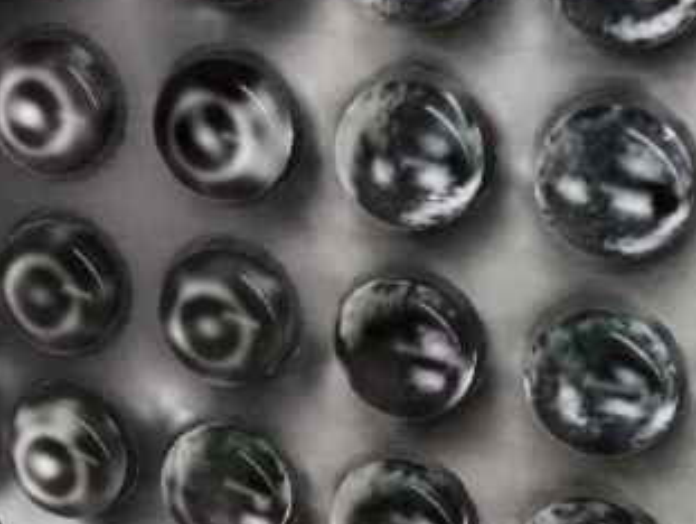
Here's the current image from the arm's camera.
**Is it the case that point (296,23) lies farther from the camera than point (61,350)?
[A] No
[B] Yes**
[A]

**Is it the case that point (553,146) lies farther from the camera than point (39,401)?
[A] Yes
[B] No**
[B]

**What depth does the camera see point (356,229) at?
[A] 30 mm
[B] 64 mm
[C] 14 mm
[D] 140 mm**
[D]

